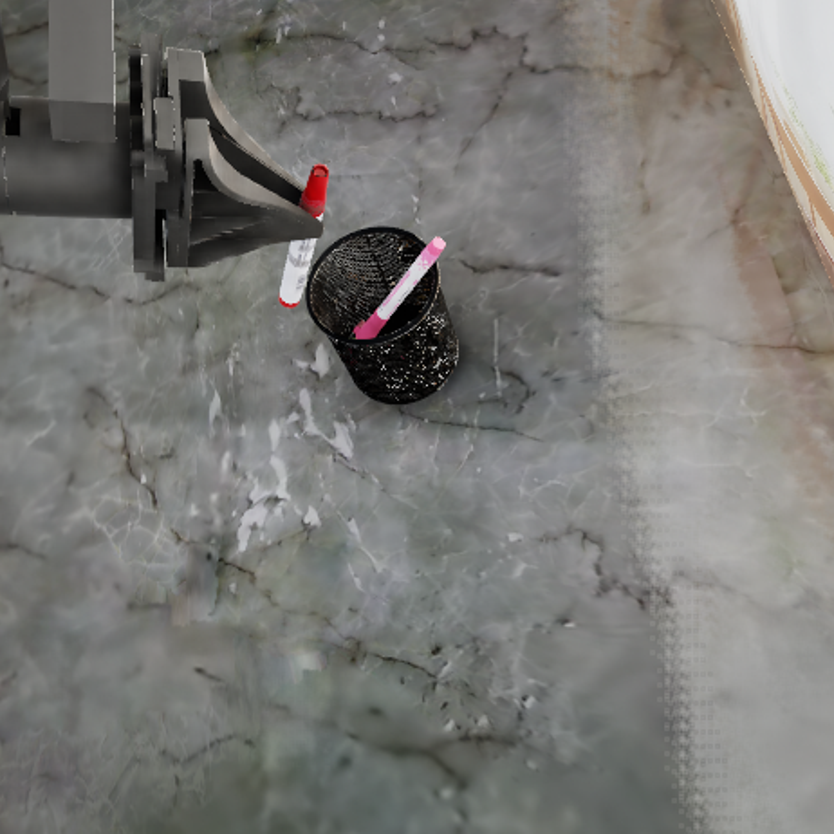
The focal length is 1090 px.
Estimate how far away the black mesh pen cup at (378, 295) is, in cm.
77.5
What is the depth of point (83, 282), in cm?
87.9
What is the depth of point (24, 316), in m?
0.873
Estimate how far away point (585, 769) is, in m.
0.653
